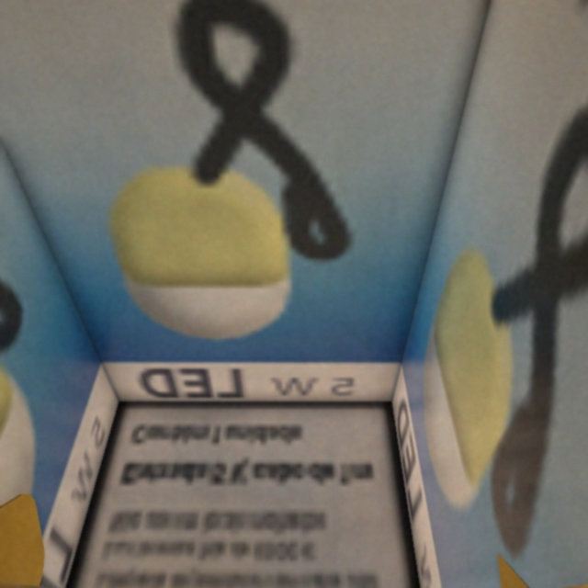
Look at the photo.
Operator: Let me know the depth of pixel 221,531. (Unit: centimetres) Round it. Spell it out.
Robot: Nine centimetres
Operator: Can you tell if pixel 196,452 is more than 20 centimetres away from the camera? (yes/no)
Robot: No
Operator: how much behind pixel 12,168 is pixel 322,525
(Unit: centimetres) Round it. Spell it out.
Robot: Two centimetres
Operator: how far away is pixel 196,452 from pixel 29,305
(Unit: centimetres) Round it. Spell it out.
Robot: Five centimetres
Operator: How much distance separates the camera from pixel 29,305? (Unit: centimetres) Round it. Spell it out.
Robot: Seven centimetres
